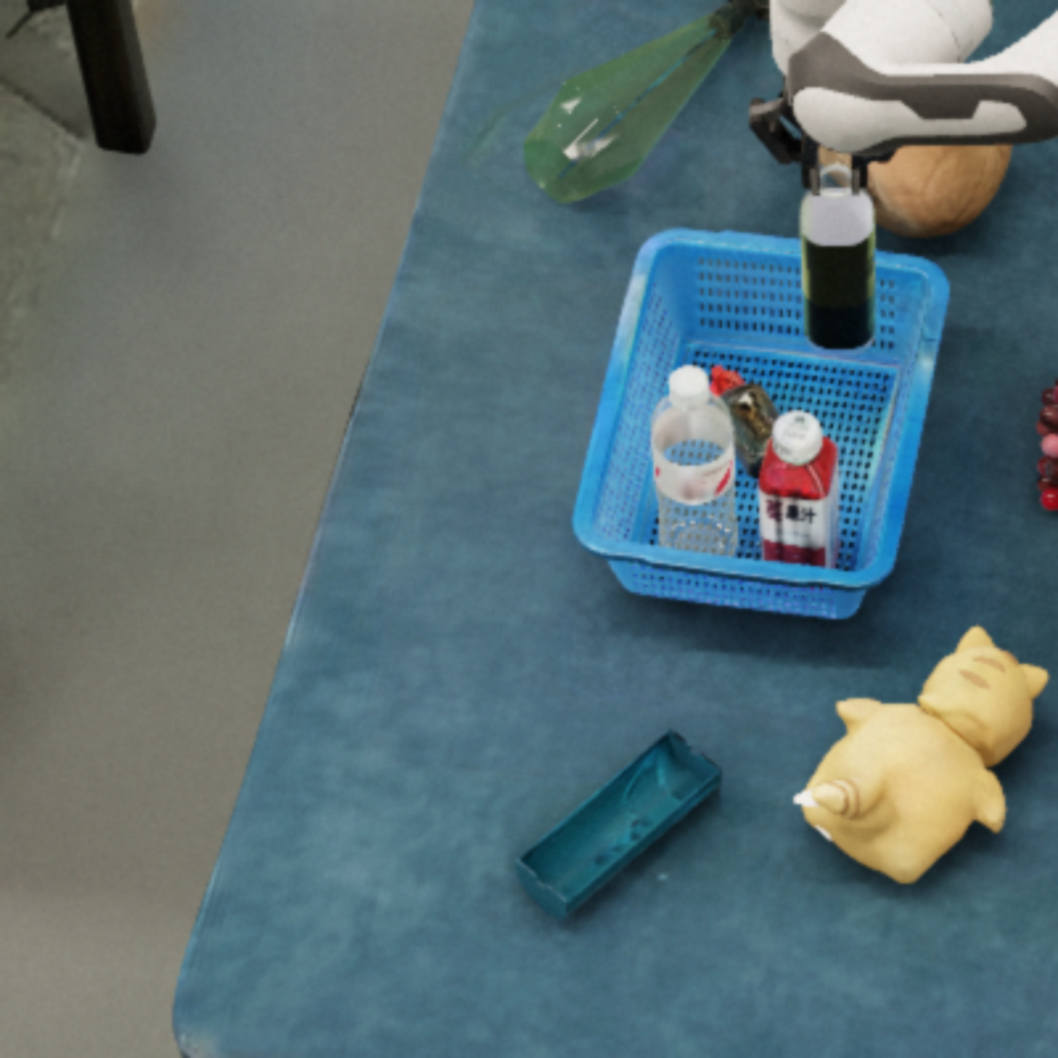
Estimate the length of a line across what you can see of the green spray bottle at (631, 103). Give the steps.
Actual size: about 8.5 cm
Endpoints: (587, 71), (666, 129)
Size in the image = sqrt((666 - 587)^2 + (129 - 71)^2) = 98 px
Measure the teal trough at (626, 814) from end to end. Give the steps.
Actual size: about 18.0 cm
Endpoints: (531, 896), (698, 754)
Size in the image = sqrt((698 - 531)^2 + (896 - 754)^2) = 219 px
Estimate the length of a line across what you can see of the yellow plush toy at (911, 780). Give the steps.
Actual size: about 21.4 cm
Endpoints: (872, 867), (981, 629)
Size in the image = sqrt((981 - 872)^2 + (867 - 629)^2) = 262 px
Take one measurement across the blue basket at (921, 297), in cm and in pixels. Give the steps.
Actual size: about 32.4 cm
Endpoints: (721, 605), (794, 238)
Size in the image = sqrt((794 - 721)^2 + (605 - 238)^2) = 374 px
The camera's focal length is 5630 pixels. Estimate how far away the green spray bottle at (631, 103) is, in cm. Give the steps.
Depth = focal length * actual size / size in the image = 5630 * 8.5 / 98 = 488.3 cm
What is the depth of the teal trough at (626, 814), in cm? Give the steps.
Depth = focal length * actual size / size in the image = 5630 * 18.0 / 219 = 462.7 cm
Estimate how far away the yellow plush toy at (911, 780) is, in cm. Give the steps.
Depth = focal length * actual size / size in the image = 5630 * 21.4 / 262 = 459.9 cm
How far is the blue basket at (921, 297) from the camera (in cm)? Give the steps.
Depth = focal length * actual size / size in the image = 5630 * 32.4 / 374 = 487.7 cm
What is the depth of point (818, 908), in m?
4.448
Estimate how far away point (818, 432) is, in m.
4.489
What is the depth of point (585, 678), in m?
4.583
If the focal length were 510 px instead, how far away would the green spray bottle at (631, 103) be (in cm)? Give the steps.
Depth = focal length * actual size / size in the image = 510 * 8.5 / 98 = 44.2 cm
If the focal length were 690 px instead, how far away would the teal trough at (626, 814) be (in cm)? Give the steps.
Depth = focal length * actual size / size in the image = 690 * 18.0 / 219 = 56.7 cm
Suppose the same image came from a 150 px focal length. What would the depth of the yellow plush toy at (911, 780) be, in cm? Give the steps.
Depth = focal length * actual size / size in the image = 150 * 21.4 / 262 = 12.3 cm
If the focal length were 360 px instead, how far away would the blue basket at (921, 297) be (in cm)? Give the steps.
Depth = focal length * actual size / size in the image = 360 * 32.4 / 374 = 31.2 cm
